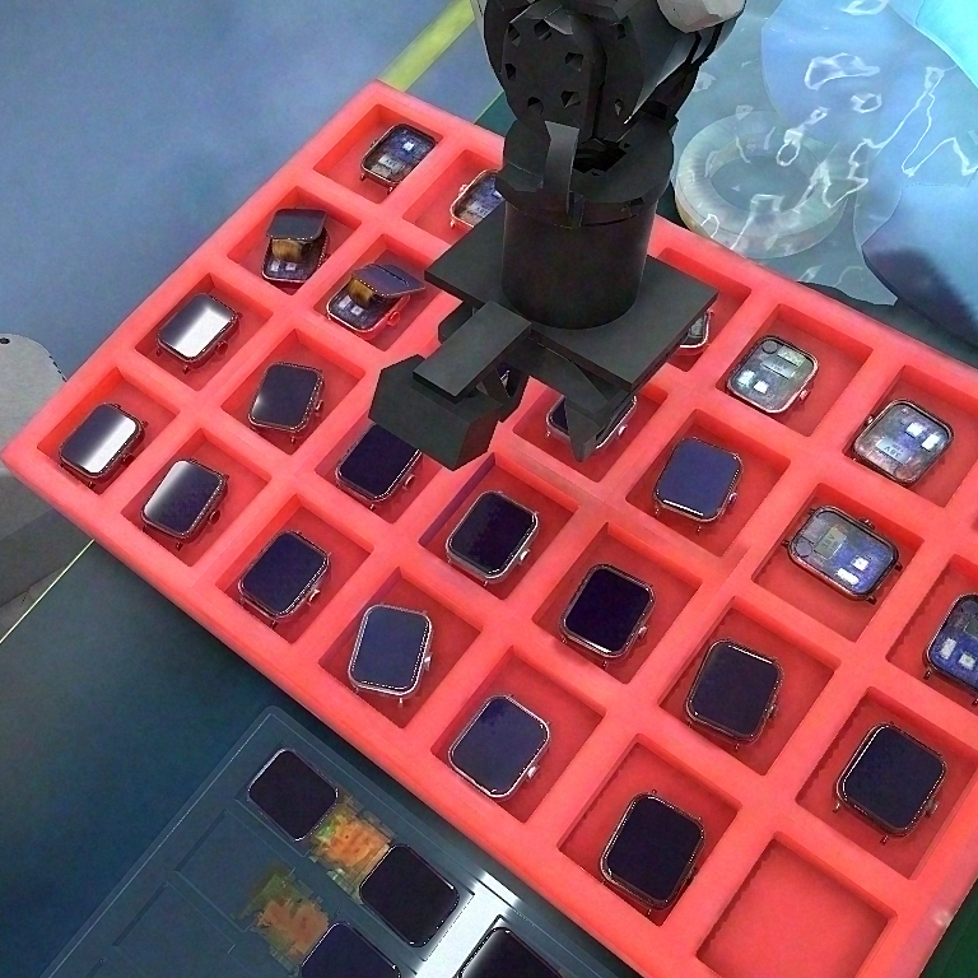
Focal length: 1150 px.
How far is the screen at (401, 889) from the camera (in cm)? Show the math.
Real size ≈ 4.0 cm
Edges: (374, 865), (441, 925)
Size in the image = √((441 − 374)² + (925 − 865)²) = 90 px
Depth = focal length × real size ÷ size in the image = 1150 × 4.0 ÷ 90 = 51.1 cm
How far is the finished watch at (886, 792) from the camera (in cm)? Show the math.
Real size ≈ 4.5 cm
Edges: (865, 825), (920, 741)
Size in the image = √((920 − 865)² + (825 − 741)²) = 100 px
Depth = focal length × real size ÷ size in the image = 1150 × 4.5 ÷ 100 = 51.8 cm
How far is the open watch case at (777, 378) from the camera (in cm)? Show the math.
Real size ≈ 3.9 cm
Edges: (741, 359), (809, 395)
Size in the image = √((809 − 741)² + (395 − 359)²) = 77 px
Depth = focal length × real size ÷ size in the image = 1150 × 3.9 ÷ 77 = 58.2 cm
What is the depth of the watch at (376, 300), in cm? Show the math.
Real size ≈ 3.7 cm
Edges: (348, 280), (399, 318)
Size in the image = √((399 − 348)² + (318 − 280)²) = 64 px
Depth = focal length × real size ÷ size in the image = 1150 × 3.7 ÷ 64 = 66.5 cm
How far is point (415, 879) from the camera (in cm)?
53.1
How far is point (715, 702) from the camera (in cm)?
52.7
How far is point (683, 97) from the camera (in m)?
0.428
